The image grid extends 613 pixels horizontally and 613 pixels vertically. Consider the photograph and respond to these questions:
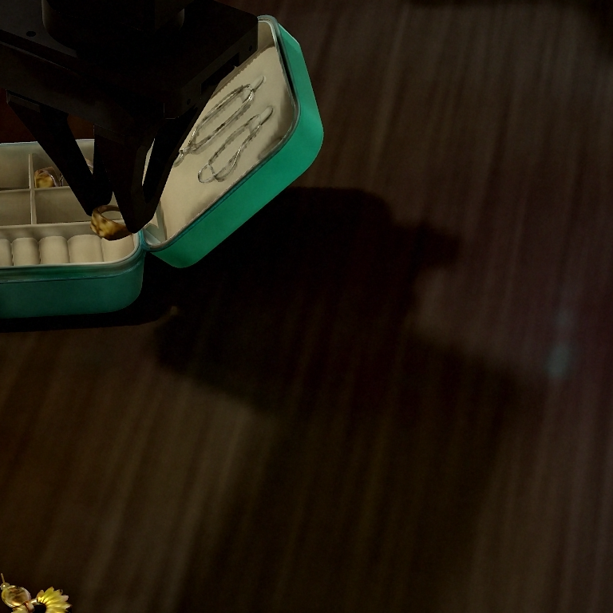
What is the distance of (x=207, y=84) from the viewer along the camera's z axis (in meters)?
0.972

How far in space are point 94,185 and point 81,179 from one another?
0.012m

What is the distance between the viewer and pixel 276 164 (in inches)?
40.25

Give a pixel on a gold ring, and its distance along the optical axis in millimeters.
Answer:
(98,225), 1016 millimeters

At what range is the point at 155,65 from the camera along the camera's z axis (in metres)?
0.933

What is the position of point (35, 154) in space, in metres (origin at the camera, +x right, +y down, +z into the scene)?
(-0.126, -0.071, 1.113)

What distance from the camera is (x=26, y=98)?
0.964m

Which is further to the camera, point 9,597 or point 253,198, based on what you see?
point 253,198

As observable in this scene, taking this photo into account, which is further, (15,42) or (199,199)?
(199,199)

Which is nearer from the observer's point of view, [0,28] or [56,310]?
[0,28]

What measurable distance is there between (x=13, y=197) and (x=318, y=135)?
153 millimetres

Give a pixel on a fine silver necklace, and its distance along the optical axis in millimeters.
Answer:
(251, 135), 1063 millimeters

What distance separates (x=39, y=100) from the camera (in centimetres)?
95.9

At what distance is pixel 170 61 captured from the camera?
0.935 m

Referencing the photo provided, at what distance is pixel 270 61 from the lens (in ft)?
3.567

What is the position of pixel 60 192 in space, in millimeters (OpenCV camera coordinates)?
(-113, -52, 1092)

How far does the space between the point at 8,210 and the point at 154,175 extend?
113mm

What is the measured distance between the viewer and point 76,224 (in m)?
1.068

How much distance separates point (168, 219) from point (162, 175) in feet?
0.250
